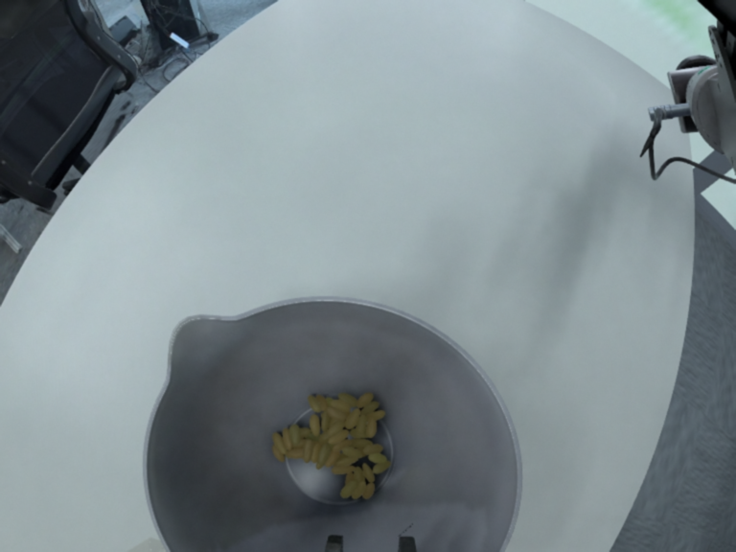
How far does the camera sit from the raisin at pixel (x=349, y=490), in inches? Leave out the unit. 9.9
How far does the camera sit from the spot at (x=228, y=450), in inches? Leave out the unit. 9.1
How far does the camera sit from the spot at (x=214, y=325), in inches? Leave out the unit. 7.1
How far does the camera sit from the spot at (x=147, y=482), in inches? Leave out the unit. 5.7
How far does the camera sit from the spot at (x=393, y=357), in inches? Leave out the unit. 9.7
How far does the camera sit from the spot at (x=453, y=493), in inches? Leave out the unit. 8.5
